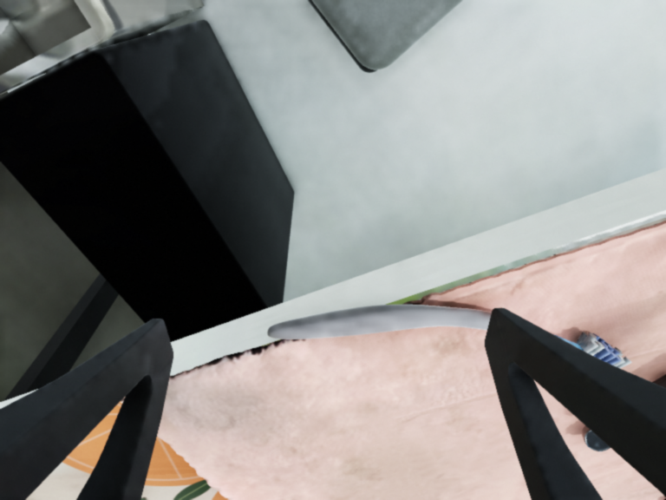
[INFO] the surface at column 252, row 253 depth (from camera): 58.6 centimeters
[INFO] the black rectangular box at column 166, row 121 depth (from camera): 47.4 centimeters
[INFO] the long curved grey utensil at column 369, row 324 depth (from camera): 19.7 centimeters
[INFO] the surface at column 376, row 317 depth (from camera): 19.8 centimeters
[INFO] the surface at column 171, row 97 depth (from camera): 51.0 centimeters
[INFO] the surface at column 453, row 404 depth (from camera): 25.6 centimeters
